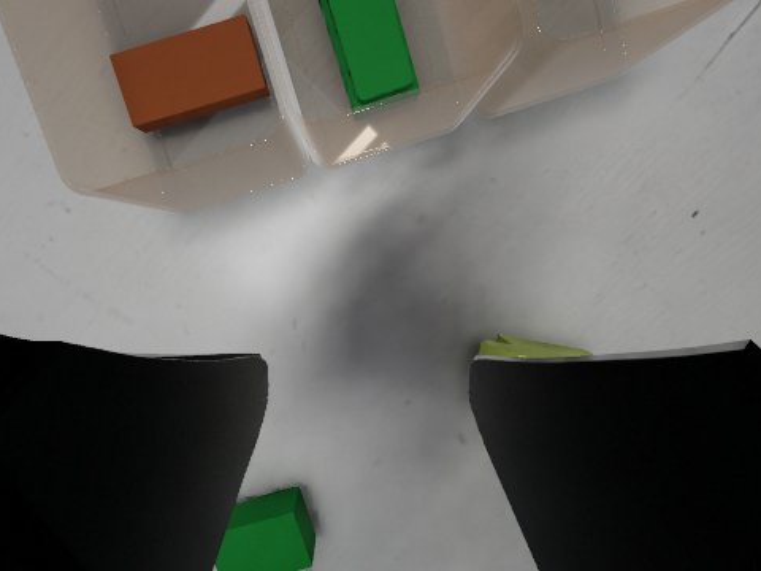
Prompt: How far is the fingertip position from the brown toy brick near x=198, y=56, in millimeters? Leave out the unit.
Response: 153

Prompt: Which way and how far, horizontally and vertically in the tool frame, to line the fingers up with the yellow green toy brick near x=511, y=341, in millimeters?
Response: right: 77 / down: 51

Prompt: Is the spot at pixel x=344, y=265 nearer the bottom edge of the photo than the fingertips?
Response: no

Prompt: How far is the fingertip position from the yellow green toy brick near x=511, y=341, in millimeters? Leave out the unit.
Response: 113

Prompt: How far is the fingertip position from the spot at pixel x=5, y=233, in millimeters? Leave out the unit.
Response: 211

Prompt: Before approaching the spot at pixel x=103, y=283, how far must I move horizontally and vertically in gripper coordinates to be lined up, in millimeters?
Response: left: 135 / down: 31

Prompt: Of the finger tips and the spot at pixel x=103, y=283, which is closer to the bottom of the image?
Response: the finger tips

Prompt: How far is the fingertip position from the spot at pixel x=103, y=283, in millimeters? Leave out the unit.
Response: 166

